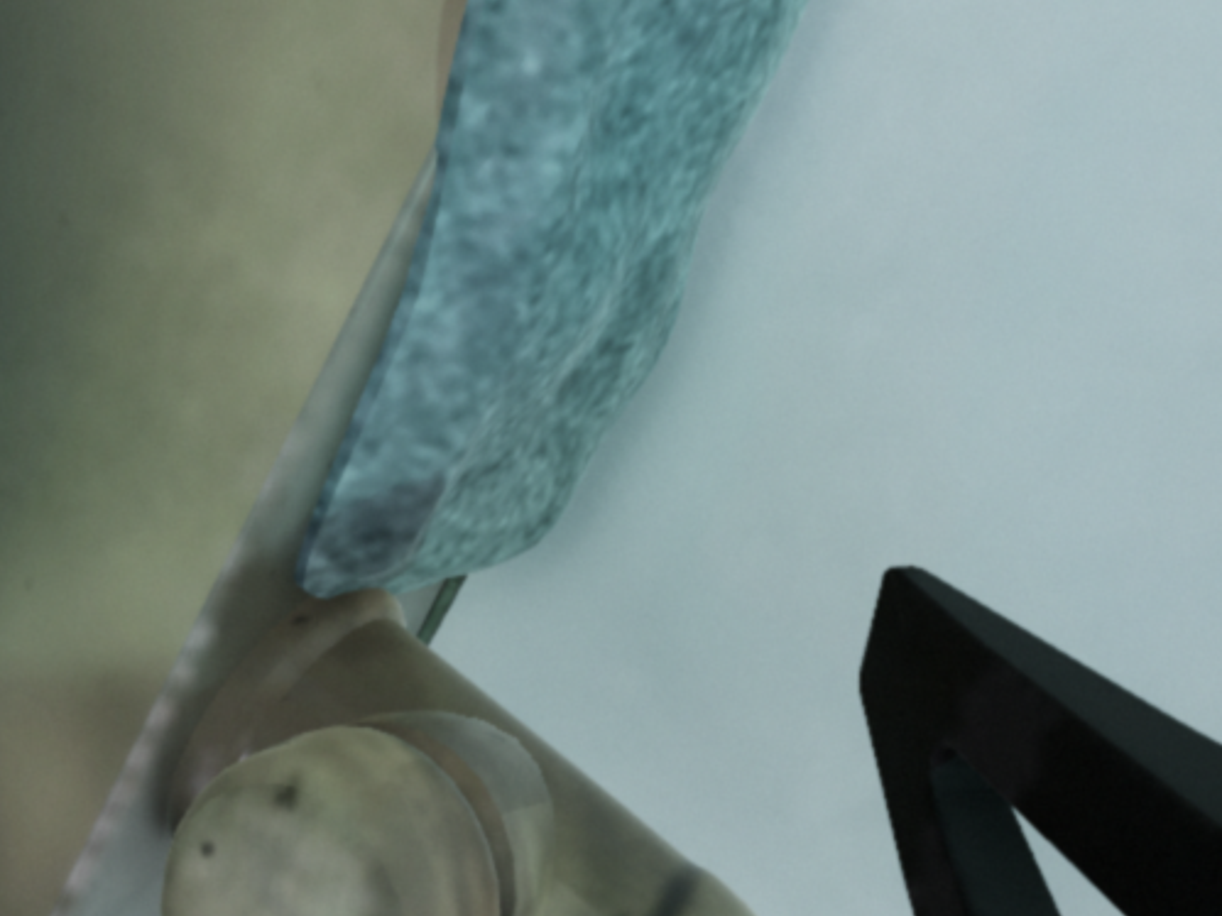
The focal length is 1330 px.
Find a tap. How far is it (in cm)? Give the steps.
Location: (297, 870)
Opposite edges: (161, 891), (498, 891)
Size in the image = 498 - 161 = 337 px
Physical size ≈ 4.0 cm
Depth = focal length · physical size / size in the image = 1330 · 4.0 / 337 = 15.8 cm
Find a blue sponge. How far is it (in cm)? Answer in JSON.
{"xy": [471, 378], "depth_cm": 18.5}
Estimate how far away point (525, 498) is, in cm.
22.3
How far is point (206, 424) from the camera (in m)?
0.184
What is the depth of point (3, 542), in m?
0.197
